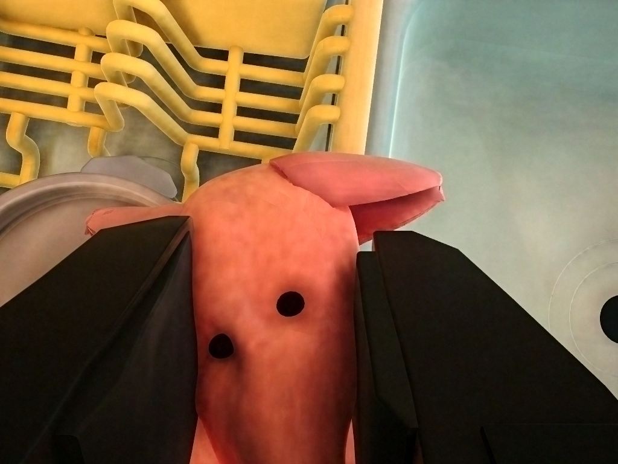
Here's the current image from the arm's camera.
The spot at (394, 212) lies at roughly 8 cm from the camera.
The spot at (373, 195) lies at a distance from the yellow dish rack @ (49, 23) of about 14 cm.
Relative to the camera, the spot at (470, 88) sits at a depth of 19 cm.
Measured in 3D, the distance from the spot at (394, 212) to the spot at (470, 88) is 13 cm.
Of the spot at (255, 232) and the yellow dish rack @ (49, 23), the one nearer the lens is the spot at (255, 232).
